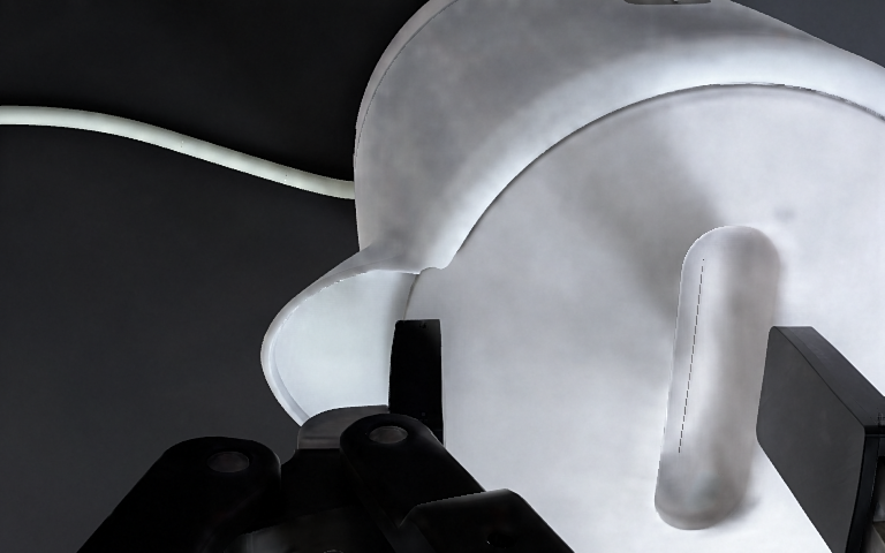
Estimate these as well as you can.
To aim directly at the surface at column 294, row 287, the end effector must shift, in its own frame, down.
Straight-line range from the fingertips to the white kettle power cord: 9.0 in.
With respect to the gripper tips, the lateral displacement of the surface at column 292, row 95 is 2.8 in left.
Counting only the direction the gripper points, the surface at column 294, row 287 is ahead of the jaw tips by 7.4 in.
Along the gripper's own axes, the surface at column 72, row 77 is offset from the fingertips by 5.6 in left, 0.8 in up and 7.3 in forward.
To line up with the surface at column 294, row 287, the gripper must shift left.
